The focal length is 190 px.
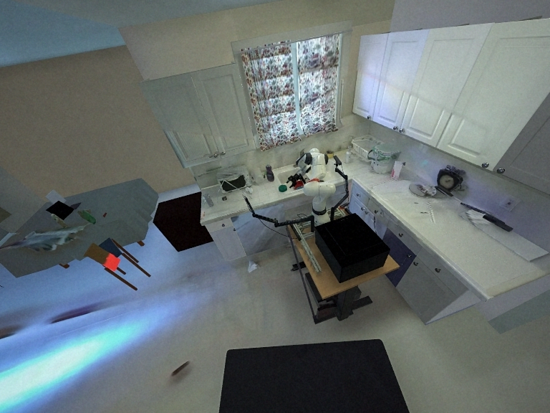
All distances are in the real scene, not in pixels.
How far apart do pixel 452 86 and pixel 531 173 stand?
0.692m

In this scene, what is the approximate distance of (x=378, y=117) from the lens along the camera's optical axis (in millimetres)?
1918

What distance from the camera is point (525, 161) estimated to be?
3.344 ft

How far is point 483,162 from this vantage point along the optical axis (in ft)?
3.913

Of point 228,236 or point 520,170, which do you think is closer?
point 520,170

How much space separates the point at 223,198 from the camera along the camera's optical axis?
2.151m

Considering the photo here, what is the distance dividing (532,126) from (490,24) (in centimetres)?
59.1

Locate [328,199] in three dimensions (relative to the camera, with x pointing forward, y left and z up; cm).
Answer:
(227.6, -65.2, 8.3)

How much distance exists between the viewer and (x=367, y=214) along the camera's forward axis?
6.794 feet

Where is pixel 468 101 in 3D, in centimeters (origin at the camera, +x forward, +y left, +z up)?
(118.3, -123.0, 66.6)

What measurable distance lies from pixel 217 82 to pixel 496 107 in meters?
1.842

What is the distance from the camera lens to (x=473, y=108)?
3.833ft

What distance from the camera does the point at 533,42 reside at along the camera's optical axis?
0.887 metres

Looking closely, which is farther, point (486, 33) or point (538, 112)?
point (486, 33)

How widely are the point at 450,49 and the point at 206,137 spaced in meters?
1.880

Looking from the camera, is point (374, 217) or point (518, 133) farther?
point (374, 217)

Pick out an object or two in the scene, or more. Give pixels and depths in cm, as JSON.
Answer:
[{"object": "white container", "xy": [382, 158], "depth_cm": 201.2}, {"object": "cupboard door", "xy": [505, 111], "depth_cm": 103.5}]

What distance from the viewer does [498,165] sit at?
1129 millimetres
